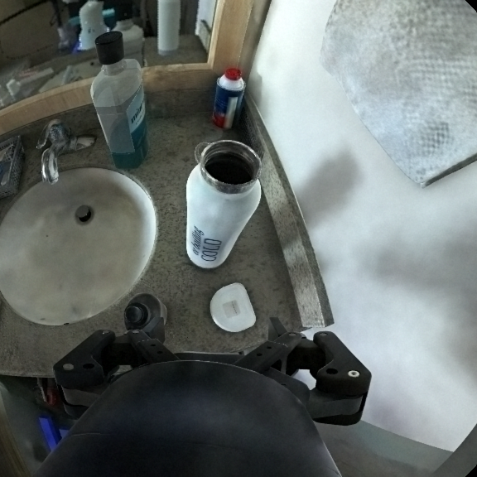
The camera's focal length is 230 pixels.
how far left or right do the fingers have to go to be in line with the white tall bottle at pixel (237, 172) For the white tall bottle at pixel (237, 172): 1.9 cm right.
Tell me which is closer to the gripper: the mouthwash bottle at pixel (115, 83) or the surface at (336, 231). That's the surface at (336, 231).
Sideways, where's the surface at (278, 195) compared to the fingertips? About 10.5 cm right.
By how much should the gripper move forward to bring its tips level with the white tall bottle at pixel (237, 172)? Estimated 5.2 cm.
Estimate the distance from the fingertips to the surface at (331, 265). roughly 22.1 cm
How far forward until the jaws are level with the surface at (278, 195)? I'd say 23.2 cm.
